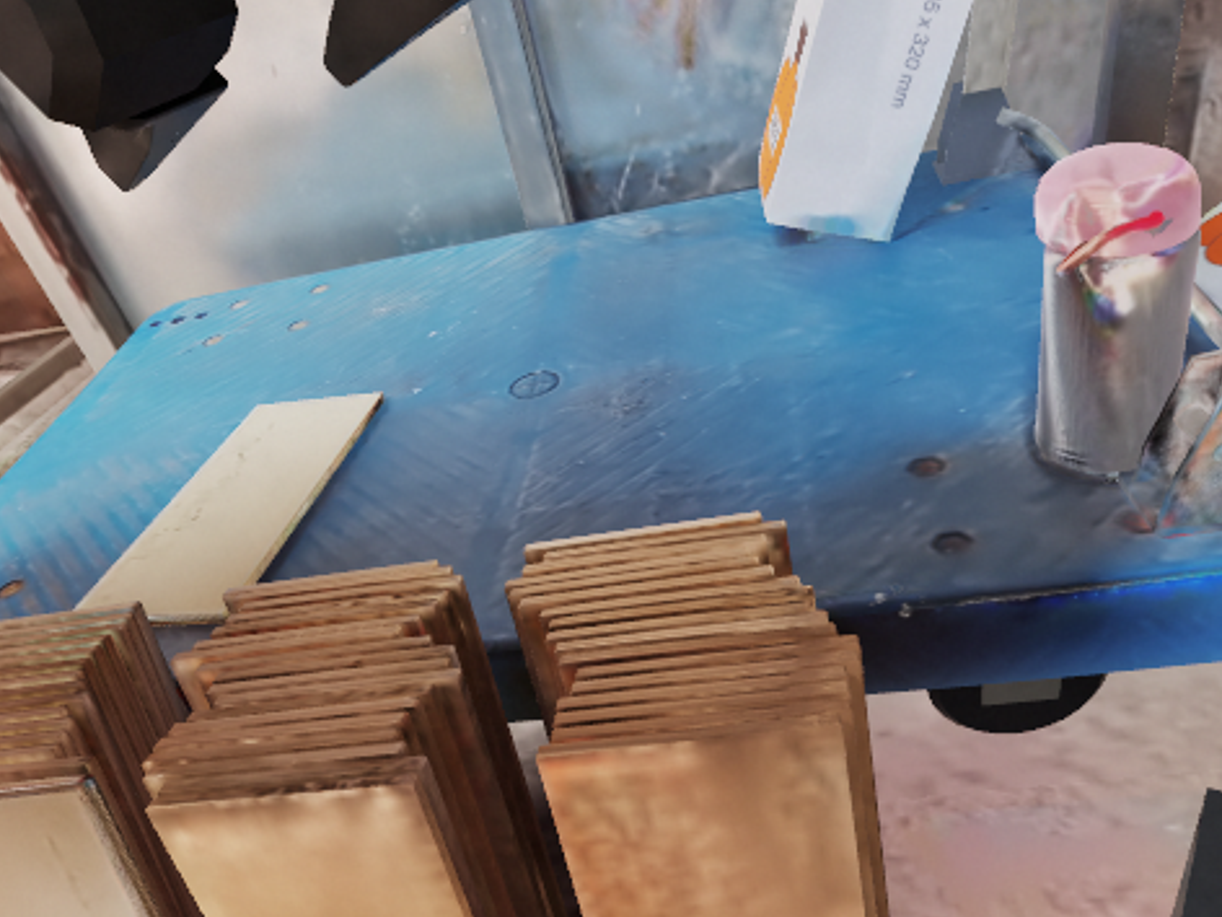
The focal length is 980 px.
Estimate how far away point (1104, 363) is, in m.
0.458
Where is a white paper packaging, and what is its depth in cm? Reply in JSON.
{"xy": [881, 71], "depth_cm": 69.0}
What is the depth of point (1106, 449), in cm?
48.5
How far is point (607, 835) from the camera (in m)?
0.368
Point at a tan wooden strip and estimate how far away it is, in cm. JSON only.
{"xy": [630, 534], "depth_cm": 44.2}
